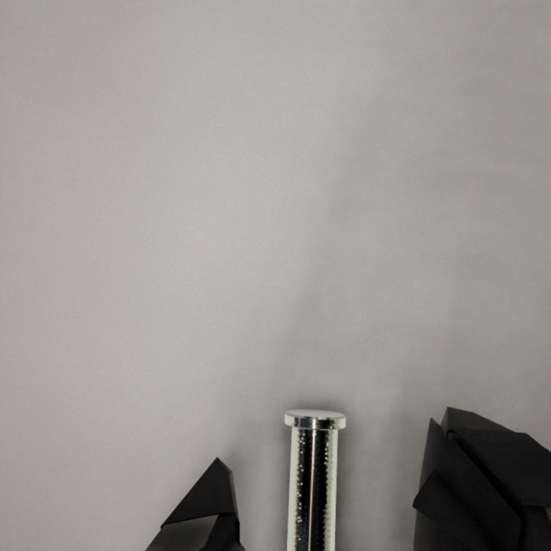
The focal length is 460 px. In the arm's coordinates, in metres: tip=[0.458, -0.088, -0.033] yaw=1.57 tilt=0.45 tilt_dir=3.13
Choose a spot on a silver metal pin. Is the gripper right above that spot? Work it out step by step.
Silver metal pin: at (320, 470)
Spot straight below the gripper: (313, 484)
Gap right in the picture ≈ 0.001 m
Gap up in the picture ≈ 0.003 m
Picture right, in the arm's axes = (cos(yaw), sin(yaw)) = (cos(1.57), sin(1.57)) = (0.001, 1.000)
Picture up, in the arm's axes = (-sin(yaw), cos(yaw)) = (-1.000, 0.001)
Move = gap right × picture right + gap up × picture up = 0.001 × (0.001, 1.000) + 0.003 × (-1.000, 0.001) = (-0.003, 0.001) m
New position = tip + move = (0.458, -0.088) + (-0.003, 0.001) = (0.455, -0.087) m
Distance to move = √((-0.003)² + 0.001²) = 0.003 m
Lined up (within 0.02 m)? 0.003 < 0.02, so yes
